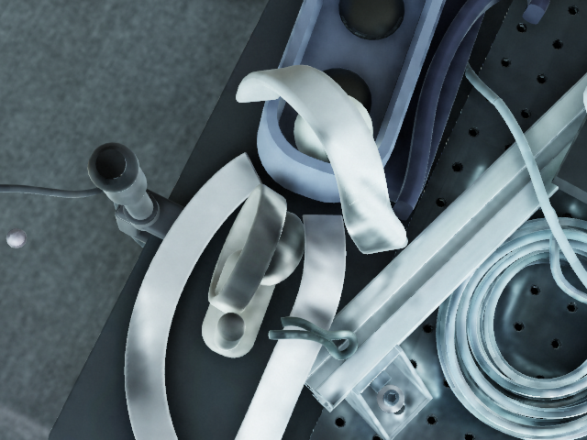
camera range to the spot at pixel column 127, row 311 (centimetres) = 117.5
the spot at pixel column 70, row 374 range from camera (centimetres) = 199.3
lens-to-spot at pixel column 88, row 412 distance (centimetres) = 116.2
distance from camera to the spot at pixel column 84, row 10 (centimetres) = 206.9
